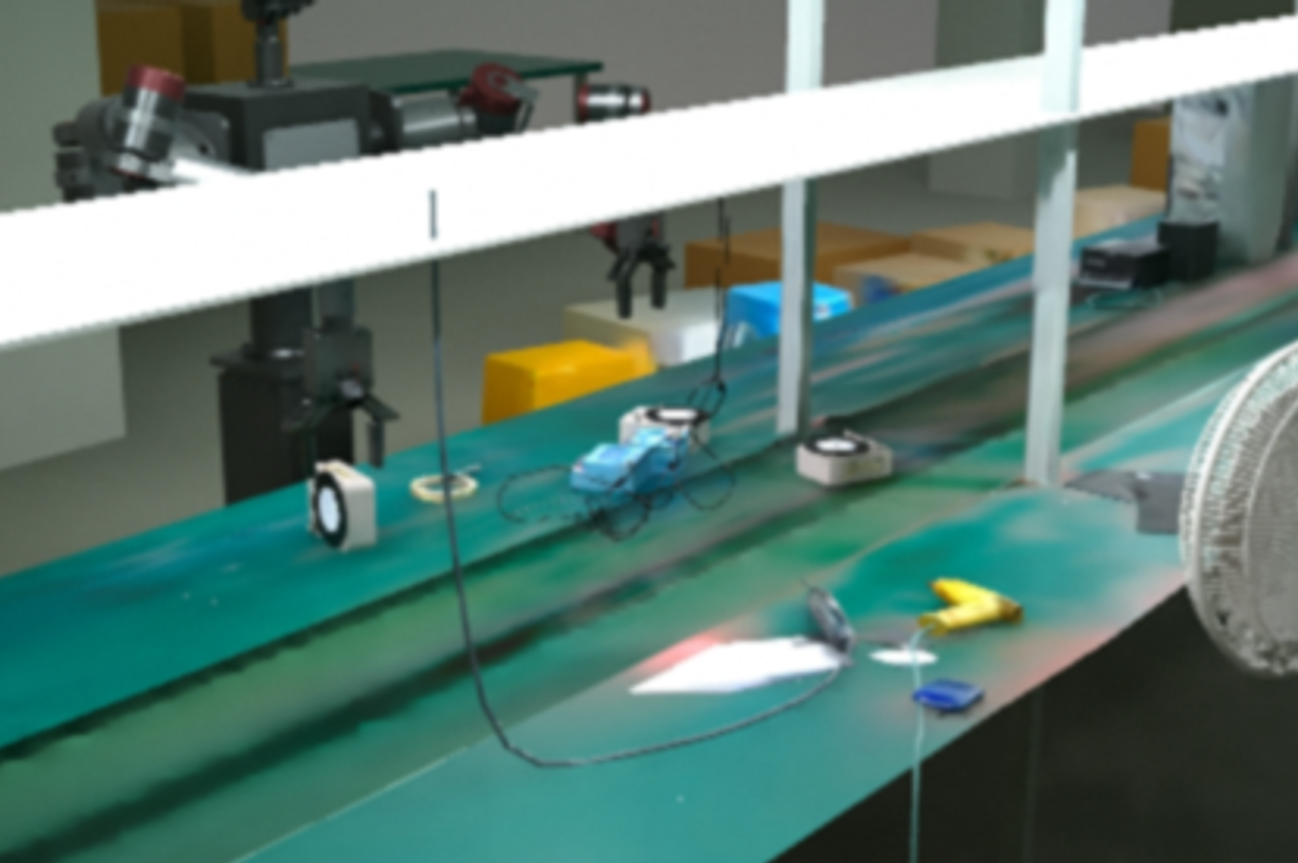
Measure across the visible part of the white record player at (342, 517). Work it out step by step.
Actual size ~ 12.2 cm
Endpoints: (342, 462), (342, 549)
Size in pixels = 549 - 462 = 87 px
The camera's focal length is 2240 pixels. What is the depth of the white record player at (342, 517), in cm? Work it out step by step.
Depth = focal length * actual size / size in pixels = 2240 * 12.2 / 87 = 314.1 cm
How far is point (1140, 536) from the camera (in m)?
3.192
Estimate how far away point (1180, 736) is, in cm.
433.9
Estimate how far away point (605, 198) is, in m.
2.398
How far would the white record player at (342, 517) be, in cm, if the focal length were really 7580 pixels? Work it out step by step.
Depth = focal length * actual size / size in pixels = 7580 * 12.2 / 87 = 1062.9 cm
